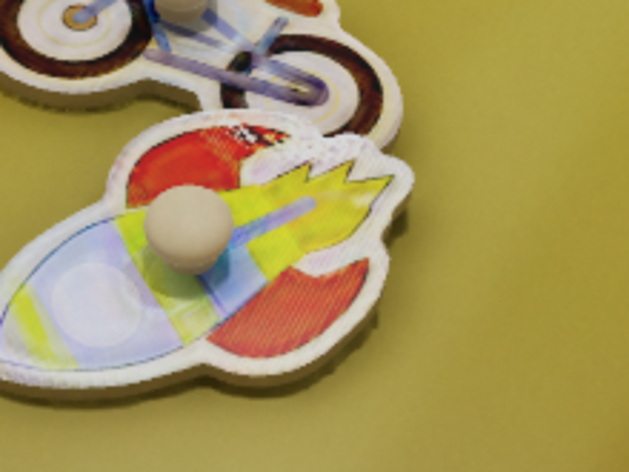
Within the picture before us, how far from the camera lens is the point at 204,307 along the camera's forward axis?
255 mm

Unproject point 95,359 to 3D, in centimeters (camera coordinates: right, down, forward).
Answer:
(-2.9, 1.6, 25.0)

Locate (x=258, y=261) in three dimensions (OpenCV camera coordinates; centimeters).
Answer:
(-0.8, 0.4, 26.0)

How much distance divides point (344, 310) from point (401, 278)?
1.4cm

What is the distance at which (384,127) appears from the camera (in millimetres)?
279

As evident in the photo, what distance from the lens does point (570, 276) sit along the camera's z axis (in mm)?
268

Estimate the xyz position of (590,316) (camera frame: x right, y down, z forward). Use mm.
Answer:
(39, 11, 264)

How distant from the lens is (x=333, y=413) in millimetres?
252

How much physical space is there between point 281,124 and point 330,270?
26 mm

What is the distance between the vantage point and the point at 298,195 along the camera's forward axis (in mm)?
266

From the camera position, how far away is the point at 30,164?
0.276 meters

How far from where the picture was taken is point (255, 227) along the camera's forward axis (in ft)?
0.862

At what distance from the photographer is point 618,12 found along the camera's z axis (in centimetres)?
30.2

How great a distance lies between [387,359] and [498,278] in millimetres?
22

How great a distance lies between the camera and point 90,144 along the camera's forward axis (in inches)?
10.98
